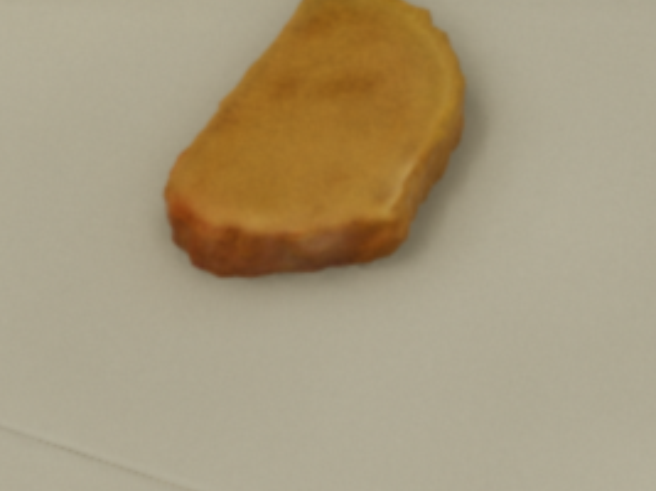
* **estimated depth of the spot at (534, 234):** 1.36 m.
* **the brown bread slice at (357, 67) z distance from camera:** 1.39 m.
* **distance camera to the spot at (480, 408):** 1.31 m.
